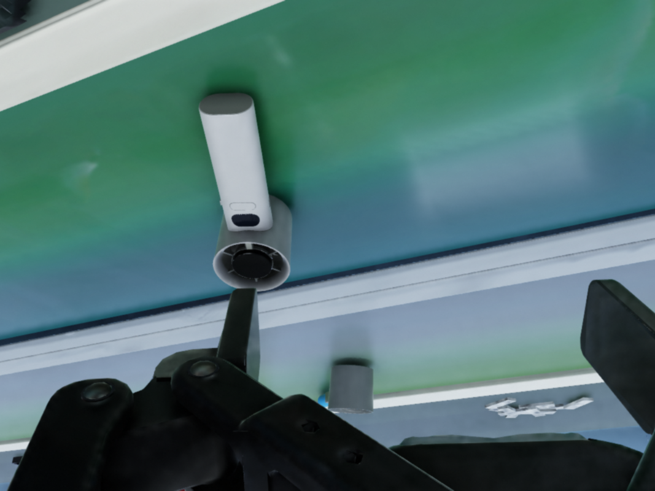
Relative to the camera, the spot at pixel (246, 302) sits at a depth of 15 centimeters.
As the crow flies, the spot at pixel (246, 302) to the spot at pixel (96, 135) is 32 centimeters.
Between the spot at pixel (350, 296) and the spot at pixel (185, 471), the one lying at greater depth is the spot at pixel (350, 296).
Depth-wise, of the spot at pixel (150, 43) and the spot at pixel (100, 404), the nearer is the spot at pixel (100, 404).
Measured from the camera, the closer of the spot at pixel (96, 135) and the spot at pixel (174, 220) is the spot at pixel (96, 135).
